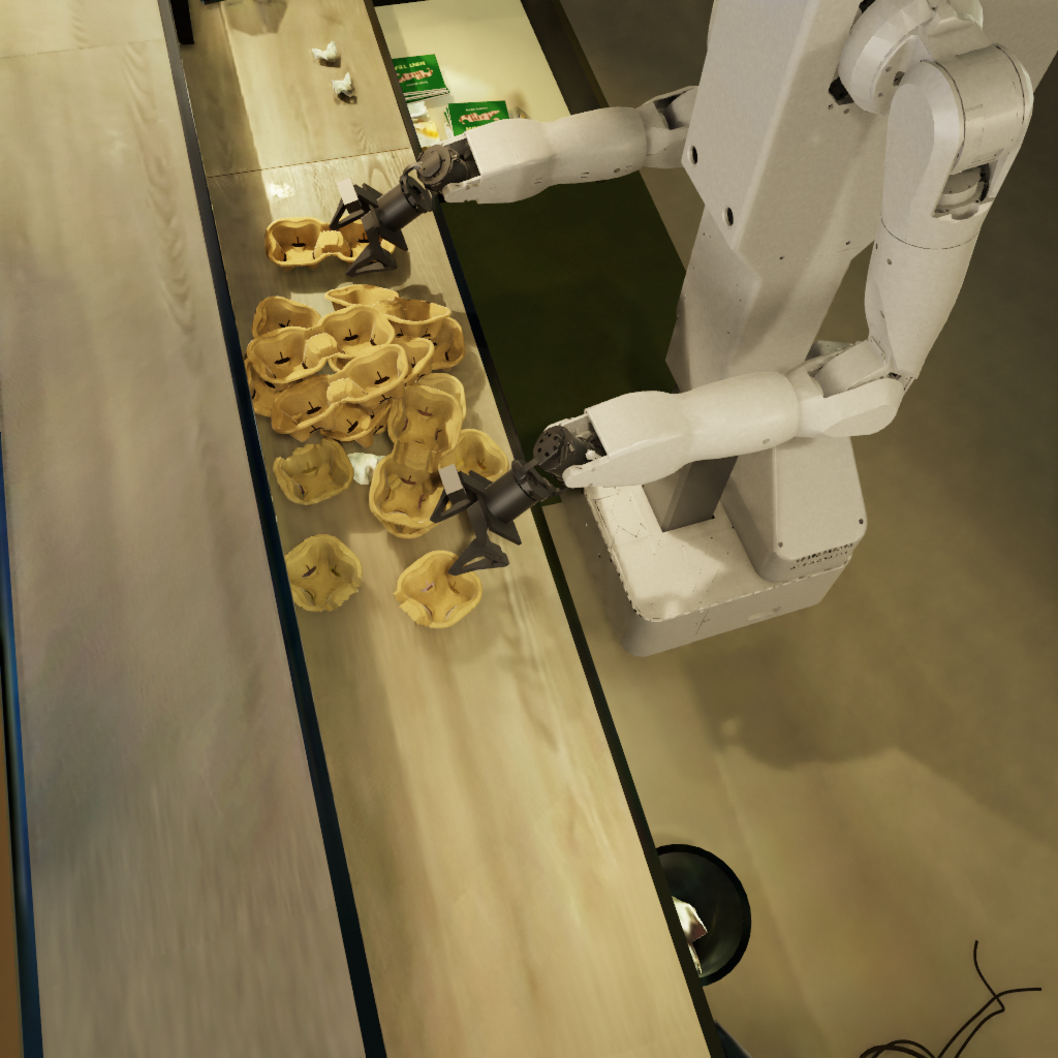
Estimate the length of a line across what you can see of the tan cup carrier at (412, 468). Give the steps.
Physical span ≈ 21.7 cm
Opposite edges: (398, 524), (433, 388)
Span in pixels = sqrt((433 - 398)^2 + (524 - 388)^2) = 140 px
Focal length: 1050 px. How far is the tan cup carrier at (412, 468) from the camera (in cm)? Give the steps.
Depth = focal length * physical span / span in pixels = 1050 * 21.7 / 140 = 162.8 cm
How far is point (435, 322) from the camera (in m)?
1.653
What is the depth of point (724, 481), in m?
2.100
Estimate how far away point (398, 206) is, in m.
1.615
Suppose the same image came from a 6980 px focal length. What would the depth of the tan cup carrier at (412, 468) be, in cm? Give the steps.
Depth = focal length * physical span / span in pixels = 6980 * 21.7 / 140 = 1081.9 cm
